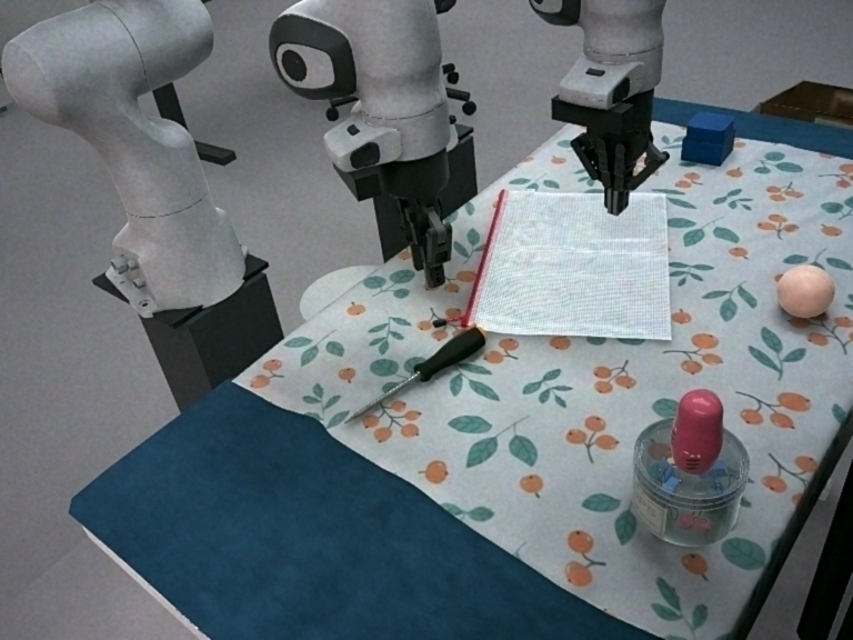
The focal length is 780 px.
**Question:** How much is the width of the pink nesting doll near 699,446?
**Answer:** Something like 4 cm.

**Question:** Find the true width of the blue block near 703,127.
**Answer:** 8 cm

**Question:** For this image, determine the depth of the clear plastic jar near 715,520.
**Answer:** The clear plastic jar near 715,520 sits about 67 cm away.

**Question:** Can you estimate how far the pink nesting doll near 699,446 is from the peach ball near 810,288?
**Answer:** The distance is about 35 cm.

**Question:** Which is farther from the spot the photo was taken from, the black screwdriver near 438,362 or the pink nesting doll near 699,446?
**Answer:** It's the black screwdriver.

